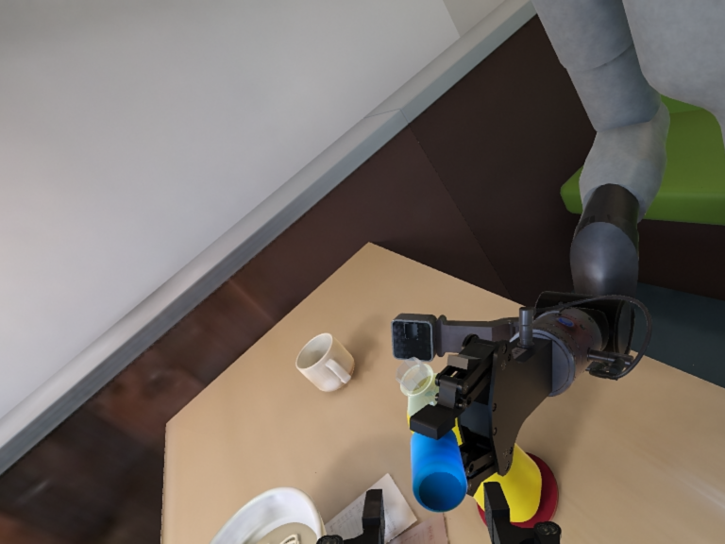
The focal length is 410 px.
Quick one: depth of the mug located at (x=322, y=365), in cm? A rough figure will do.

73 centimeters.

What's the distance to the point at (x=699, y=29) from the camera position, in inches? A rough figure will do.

9 inches.

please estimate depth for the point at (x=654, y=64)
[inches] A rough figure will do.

11 inches.

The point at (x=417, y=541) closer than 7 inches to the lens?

No.

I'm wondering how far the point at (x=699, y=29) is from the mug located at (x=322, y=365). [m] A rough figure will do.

0.65 meters.

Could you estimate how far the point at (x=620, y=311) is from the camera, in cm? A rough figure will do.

35 centimeters.

